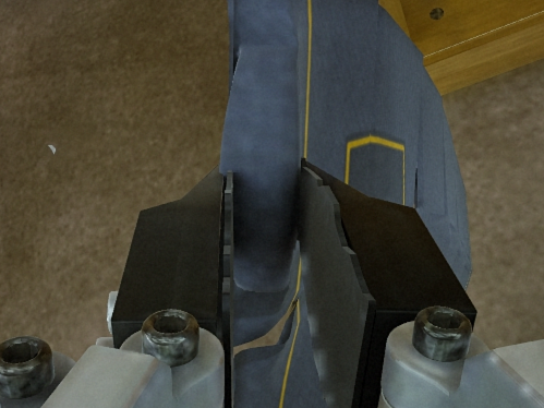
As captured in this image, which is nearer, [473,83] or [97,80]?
[473,83]

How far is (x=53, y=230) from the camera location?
93.7 cm

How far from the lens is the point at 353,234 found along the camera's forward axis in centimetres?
9.1

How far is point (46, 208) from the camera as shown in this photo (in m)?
0.954

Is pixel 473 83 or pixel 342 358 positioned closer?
pixel 342 358

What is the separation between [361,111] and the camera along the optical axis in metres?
0.201

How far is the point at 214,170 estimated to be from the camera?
121 millimetres

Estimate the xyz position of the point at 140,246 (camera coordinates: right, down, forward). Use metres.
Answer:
(-0.016, 0.005, 0.088)

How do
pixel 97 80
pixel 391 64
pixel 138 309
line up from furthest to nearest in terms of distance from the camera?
pixel 97 80 > pixel 391 64 > pixel 138 309

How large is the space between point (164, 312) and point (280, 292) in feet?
0.240

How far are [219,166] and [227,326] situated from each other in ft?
0.158

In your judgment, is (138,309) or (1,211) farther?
(1,211)

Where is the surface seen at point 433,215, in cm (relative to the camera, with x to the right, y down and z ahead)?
(7.3, 0.5, 33.2)

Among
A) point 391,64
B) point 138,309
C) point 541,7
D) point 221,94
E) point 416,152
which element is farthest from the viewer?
point 221,94

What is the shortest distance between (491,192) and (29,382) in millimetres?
752

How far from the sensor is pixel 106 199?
92.7cm

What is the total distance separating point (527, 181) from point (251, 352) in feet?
2.192

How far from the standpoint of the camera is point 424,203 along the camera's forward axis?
0.991 feet

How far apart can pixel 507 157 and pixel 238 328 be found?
0.684 m

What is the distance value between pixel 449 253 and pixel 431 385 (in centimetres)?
37.0

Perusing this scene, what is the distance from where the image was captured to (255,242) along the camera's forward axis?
0.388 ft

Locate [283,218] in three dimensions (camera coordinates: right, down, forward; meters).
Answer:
(0.002, 0.002, 0.118)

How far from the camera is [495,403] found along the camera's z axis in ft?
0.189
